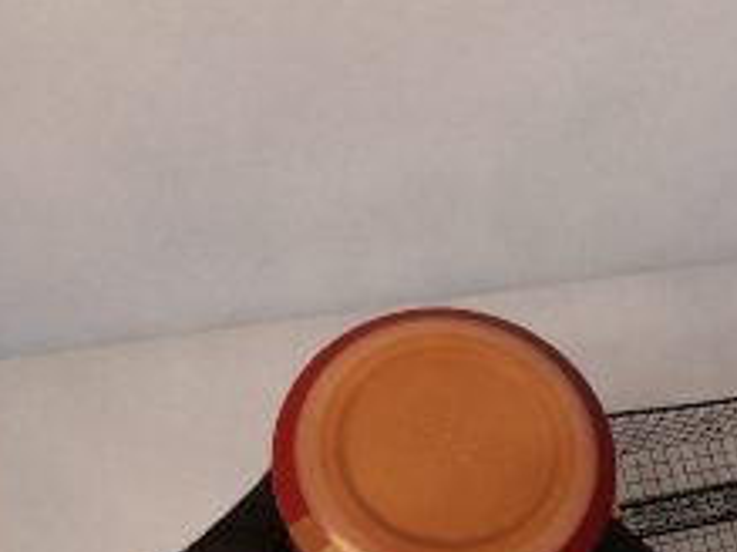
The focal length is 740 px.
### i need the depth for the dark soy sauce bottle located at (418, 496)
In millimetres, please. Answer in a sentence.
The camera is separated from the dark soy sauce bottle located at (418, 496) by 60 mm.

### i need the depth for the spot at (442, 459)
In millimetres, please. Answer in a sentence.
The camera is separated from the spot at (442, 459) by 62 mm.

### i need the depth for the spot at (418, 281)
In millimetres, please. Answer in a sentence.
The camera is separated from the spot at (418, 281) by 637 mm.

### i need the depth for the spot at (620, 378)
In millimetres, please. Answer in a sentence.
The camera is separated from the spot at (620, 378) by 613 mm.

### i need the depth for the spot at (129, 341)
In millimetres, please. Answer in a sentence.
The camera is separated from the spot at (129, 341) by 645 mm.

### i need the depth for the spot at (79, 132)
In millimetres, please. Answer in a sentence.
The camera is separated from the spot at (79, 132) by 449 mm.

### Depth to the spot at (536, 122), please. In millimetres, please. Answer in a sentence.
The range from the camera to the spot at (536, 122) is 502 mm.

### Camera distance of the spot at (509, 328)? In millimetres, please. Answer in a sentence.
The distance from the camera to the spot at (509, 328) is 71 mm.

